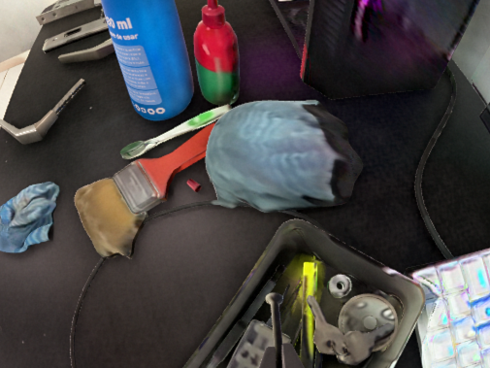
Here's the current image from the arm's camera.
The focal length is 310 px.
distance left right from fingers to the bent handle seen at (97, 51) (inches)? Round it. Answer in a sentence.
The side-to-side move that centers the gripper on the bent handle seen at (97, 51) is 8 inches to the left.
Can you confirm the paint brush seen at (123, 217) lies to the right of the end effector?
no
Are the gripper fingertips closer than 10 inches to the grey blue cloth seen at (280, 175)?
yes
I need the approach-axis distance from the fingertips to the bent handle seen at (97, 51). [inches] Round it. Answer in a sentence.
Counting only the direction the gripper points, the bent handle seen at (97, 51) is ahead of the jaw tips by 11 inches.
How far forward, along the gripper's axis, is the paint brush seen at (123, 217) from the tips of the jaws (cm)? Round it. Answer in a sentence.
For the fingertips to be even with the paint brush seen at (123, 217), the arm must advance 13 centimetres.
